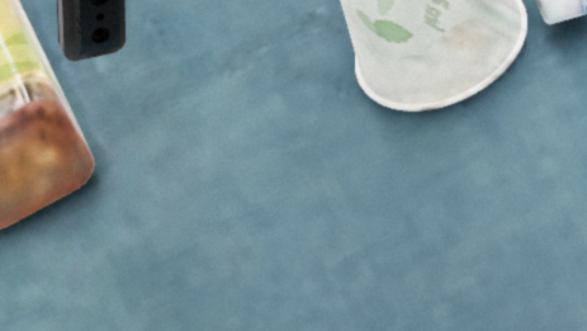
Q1. Estimate depth: point (226, 236).
A1. The distance between the lens and point (226, 236) is 1.26 m.

Q2. How far into the scene is point (359, 209), counting from the camera?
A2. In this image, the depth of point (359, 209) is roughly 1.25 m.

Q3. Along the viewing direction, how far away is point (152, 109)?
A3. The range from the camera to point (152, 109) is 1.32 m.

Q4. Please report the distance between the lens and point (221, 131).
A4. Looking through the camera, point (221, 131) is about 1.30 m away.

Q5. If I'm looking through this camera, how far away is point (304, 33)?
A5. In camera coordinates, point (304, 33) has a depth of 1.32 m.

Q6. please estimate depth for point (36, 55)
A6. Point (36, 55) has a depth from the camera of 1.29 m.

Q7. What's the distance to point (364, 12) from the camera position?
A7. The distance between the camera and point (364, 12) comes out to 1.23 m.

